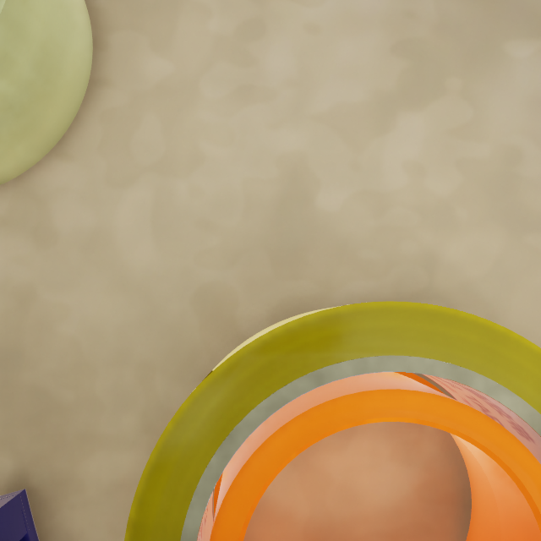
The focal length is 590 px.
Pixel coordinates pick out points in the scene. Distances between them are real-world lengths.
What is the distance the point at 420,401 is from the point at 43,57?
0.114 meters

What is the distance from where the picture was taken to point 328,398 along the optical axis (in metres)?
0.115

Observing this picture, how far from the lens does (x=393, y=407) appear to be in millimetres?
113

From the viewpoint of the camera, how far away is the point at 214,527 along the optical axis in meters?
0.111

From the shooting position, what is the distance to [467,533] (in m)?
0.157

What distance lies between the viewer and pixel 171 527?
11.0 cm

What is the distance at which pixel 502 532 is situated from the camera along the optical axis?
133mm

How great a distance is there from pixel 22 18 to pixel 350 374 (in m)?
0.100

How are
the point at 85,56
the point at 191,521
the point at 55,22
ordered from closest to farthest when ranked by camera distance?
1. the point at 191,521
2. the point at 55,22
3. the point at 85,56

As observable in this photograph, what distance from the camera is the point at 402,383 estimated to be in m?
0.125

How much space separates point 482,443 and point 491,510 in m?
0.042

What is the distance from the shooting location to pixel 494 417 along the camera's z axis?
0.441ft

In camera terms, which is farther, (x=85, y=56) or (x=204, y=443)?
(x=85, y=56)

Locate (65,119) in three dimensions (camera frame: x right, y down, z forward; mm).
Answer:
(-56, -42, 162)

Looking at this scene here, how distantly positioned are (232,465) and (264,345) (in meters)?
0.032

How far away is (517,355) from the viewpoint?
0.374 ft

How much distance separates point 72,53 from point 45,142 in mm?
25

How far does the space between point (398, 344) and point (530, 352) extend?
1.01 inches

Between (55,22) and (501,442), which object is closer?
(501,442)

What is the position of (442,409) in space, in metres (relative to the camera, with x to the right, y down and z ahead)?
(0.033, 0.027, 0.113)

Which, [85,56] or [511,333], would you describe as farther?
[85,56]

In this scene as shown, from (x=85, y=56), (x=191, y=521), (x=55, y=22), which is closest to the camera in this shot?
(x=191, y=521)

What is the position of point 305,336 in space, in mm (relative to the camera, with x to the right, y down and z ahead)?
(7, 13, 113)
